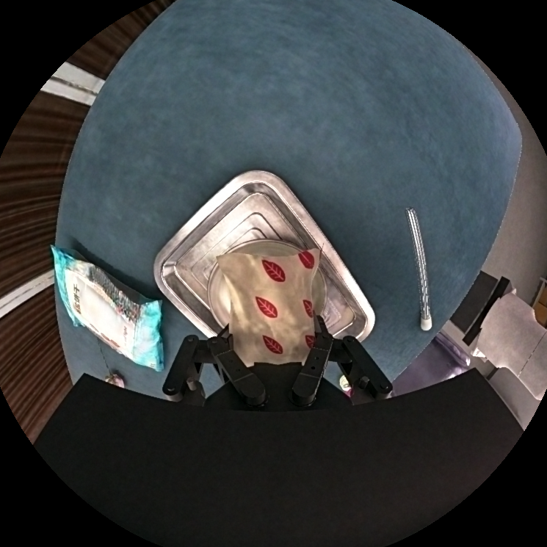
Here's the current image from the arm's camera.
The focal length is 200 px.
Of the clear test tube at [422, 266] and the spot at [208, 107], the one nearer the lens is the spot at [208, 107].
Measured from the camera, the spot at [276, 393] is 10 cm away.
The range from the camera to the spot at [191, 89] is 15 cm.
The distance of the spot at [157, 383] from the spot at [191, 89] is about 47 cm.
